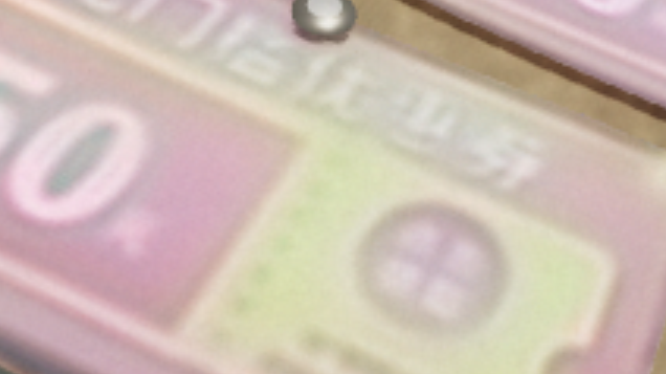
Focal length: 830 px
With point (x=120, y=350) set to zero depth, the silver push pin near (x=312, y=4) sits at 3.3 centimetres.
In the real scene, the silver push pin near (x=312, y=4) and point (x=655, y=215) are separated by 6.3 centimetres, point to point.
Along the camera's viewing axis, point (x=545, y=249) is 11.6 centimetres out.
